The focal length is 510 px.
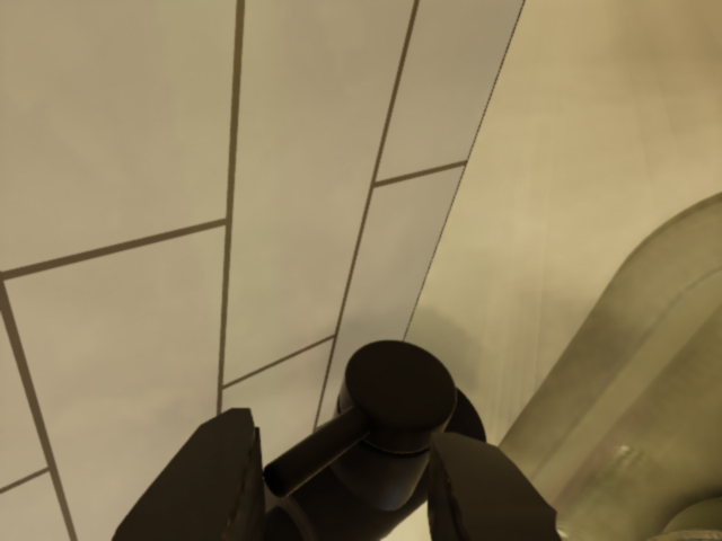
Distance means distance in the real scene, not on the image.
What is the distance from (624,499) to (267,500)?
0.151 metres

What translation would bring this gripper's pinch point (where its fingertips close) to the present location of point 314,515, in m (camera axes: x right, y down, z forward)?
(-0.010, 0.020, 0.020)

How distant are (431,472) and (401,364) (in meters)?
0.032

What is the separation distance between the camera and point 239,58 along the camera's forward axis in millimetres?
78

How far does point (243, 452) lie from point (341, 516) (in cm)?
5.4

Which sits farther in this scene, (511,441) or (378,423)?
(511,441)

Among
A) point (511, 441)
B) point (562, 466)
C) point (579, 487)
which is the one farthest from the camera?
point (579, 487)

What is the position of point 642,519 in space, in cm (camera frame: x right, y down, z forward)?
(11.3, 10.0, 20.4)

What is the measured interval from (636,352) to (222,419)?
9.3cm

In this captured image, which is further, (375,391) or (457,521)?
(375,391)

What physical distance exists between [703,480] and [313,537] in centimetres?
14.5

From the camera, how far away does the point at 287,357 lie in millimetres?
137

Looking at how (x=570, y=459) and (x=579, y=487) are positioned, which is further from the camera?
(x=579, y=487)

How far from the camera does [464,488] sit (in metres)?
0.085

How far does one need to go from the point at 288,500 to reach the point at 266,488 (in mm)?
12

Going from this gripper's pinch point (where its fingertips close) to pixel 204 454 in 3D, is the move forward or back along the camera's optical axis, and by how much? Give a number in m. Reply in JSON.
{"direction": "back", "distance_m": 0.018}

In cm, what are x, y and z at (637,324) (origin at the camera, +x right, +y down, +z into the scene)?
(6.1, 1.2, 11.2)

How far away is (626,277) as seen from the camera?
0.365 ft

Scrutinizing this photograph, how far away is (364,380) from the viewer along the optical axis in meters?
0.125

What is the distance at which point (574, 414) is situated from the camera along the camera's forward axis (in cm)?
13.2

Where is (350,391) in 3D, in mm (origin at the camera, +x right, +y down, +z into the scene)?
(-3, 29, 122)

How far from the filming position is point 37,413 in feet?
0.302

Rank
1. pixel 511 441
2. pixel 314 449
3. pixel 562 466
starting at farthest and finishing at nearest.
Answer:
pixel 562 466 > pixel 511 441 > pixel 314 449

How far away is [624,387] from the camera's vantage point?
0.140 metres

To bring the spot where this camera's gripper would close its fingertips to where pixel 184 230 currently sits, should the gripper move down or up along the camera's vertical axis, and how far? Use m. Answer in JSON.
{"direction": "up", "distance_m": 0.049}

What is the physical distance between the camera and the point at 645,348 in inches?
4.78

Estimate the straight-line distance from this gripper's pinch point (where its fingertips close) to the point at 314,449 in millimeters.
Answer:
9
